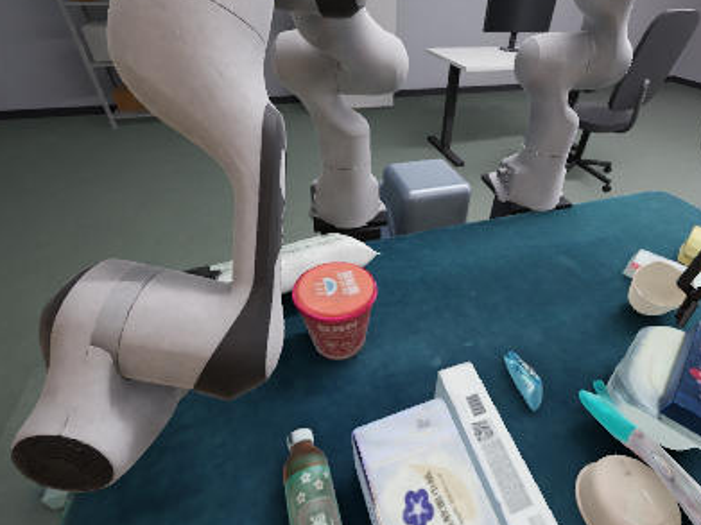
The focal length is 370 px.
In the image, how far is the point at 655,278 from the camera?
24.30 inches

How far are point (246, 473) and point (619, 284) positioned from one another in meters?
0.73

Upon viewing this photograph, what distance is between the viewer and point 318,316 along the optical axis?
497 millimetres

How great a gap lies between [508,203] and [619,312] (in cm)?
38.7

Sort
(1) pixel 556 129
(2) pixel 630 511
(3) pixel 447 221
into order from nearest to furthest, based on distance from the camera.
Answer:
(2) pixel 630 511, (1) pixel 556 129, (3) pixel 447 221

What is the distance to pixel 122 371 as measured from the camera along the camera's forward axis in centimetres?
31.8

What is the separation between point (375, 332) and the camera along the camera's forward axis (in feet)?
2.03

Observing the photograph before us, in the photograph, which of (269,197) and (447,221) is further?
(447,221)

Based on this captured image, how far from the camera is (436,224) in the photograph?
3.289 ft

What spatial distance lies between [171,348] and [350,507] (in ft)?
0.93

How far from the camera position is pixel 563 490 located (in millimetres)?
416

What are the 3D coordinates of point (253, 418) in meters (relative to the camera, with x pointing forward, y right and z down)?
(0.520, -0.125, 0.211)

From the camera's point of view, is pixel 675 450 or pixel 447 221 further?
pixel 447 221

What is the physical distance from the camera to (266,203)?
1.011ft

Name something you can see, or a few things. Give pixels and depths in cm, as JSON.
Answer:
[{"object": "lavender tissue package", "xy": [402, 457], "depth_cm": 36.9}]

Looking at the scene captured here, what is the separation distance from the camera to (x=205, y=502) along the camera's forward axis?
1.465 ft

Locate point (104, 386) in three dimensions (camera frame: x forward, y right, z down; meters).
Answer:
(0.307, -0.183, 0.094)

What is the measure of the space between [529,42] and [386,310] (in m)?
0.61
